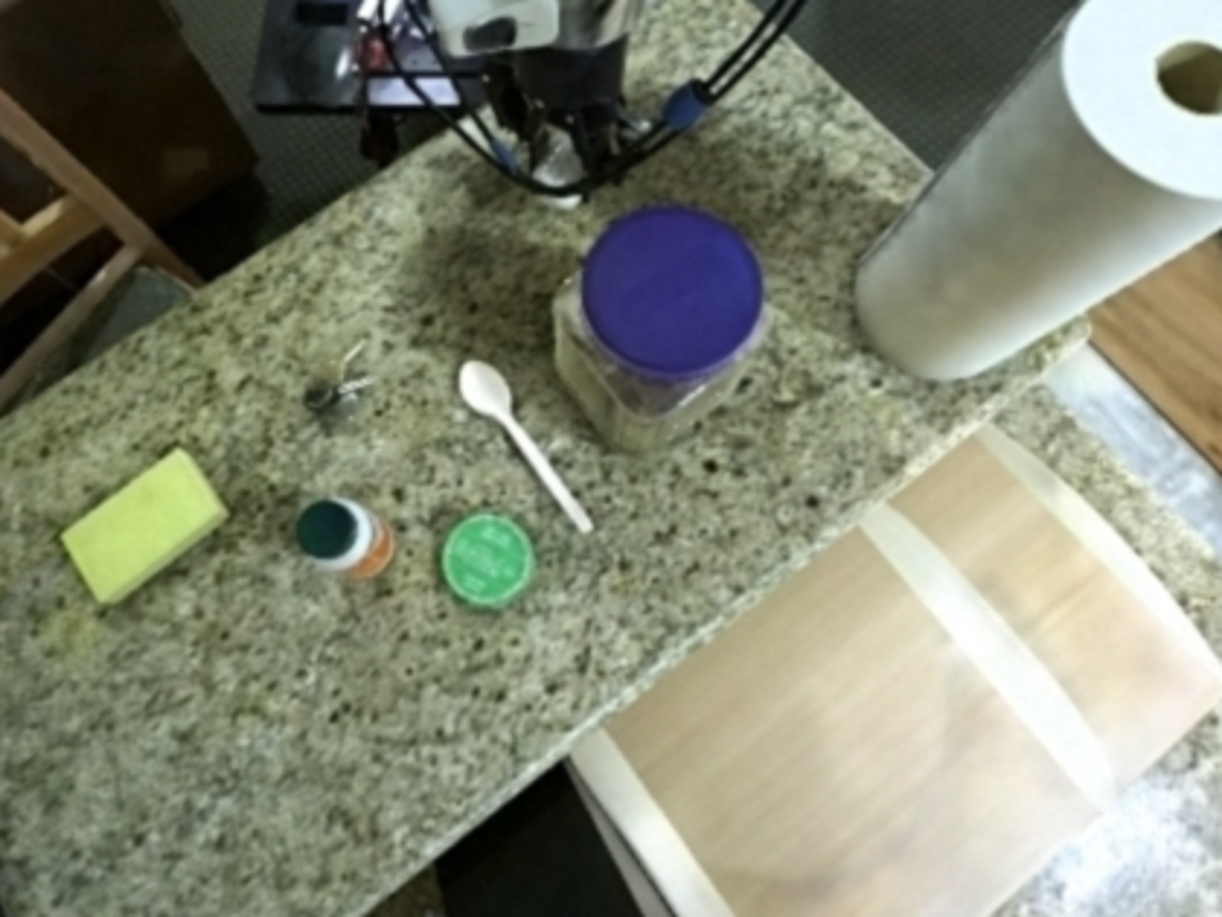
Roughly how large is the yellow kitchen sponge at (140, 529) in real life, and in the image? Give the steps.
True size ~ 11.9 cm
Edge pixels: (81, 573), (208, 480)
Size in the image = sqrt((208 - 81)**2 + (573 - 480)**2) = 157 px
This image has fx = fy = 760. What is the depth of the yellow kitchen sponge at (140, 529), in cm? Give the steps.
Distance from the camera = focal length * true size / size in the image = 760 * 11.9 / 157 = 57.6 cm
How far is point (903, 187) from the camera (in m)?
0.678
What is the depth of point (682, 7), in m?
0.750
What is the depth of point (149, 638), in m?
0.606
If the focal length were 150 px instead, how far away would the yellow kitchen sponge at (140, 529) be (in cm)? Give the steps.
Distance from the camera = focal length * true size / size in the image = 150 * 11.9 / 157 = 11.4 cm
